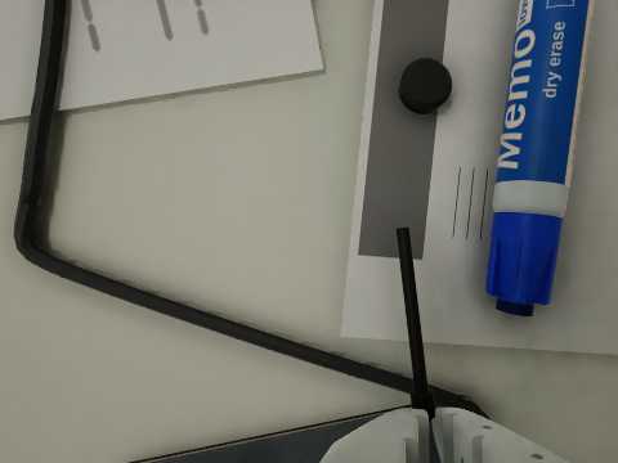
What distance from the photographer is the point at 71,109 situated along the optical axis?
0.370 feet

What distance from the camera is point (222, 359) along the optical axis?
0.356 feet

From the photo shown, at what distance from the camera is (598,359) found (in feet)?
0.32

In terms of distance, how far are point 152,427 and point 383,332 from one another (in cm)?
7.9

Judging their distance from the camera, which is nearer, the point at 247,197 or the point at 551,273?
the point at 551,273

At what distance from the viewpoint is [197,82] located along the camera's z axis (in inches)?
4.19

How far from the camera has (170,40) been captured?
10.7 centimetres

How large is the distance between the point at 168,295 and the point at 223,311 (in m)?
0.02

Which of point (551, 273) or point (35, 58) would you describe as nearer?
point (551, 273)

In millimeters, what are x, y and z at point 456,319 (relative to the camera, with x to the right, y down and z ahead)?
(47, 28, 98)

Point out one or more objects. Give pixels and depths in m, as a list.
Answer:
- blue marker [519, 178]: 0.081 m
- black screw [410, 292]: 0.070 m
- small black round cap [421, 93]: 0.093 m

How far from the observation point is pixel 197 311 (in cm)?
10.5

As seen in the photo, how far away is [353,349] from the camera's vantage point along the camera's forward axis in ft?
0.34

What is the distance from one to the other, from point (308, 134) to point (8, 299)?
0.11 m

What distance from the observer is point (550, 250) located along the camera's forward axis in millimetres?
80

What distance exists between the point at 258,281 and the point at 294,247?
1.6 cm

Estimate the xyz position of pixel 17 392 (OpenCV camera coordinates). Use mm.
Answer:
(-89, 50, 115)
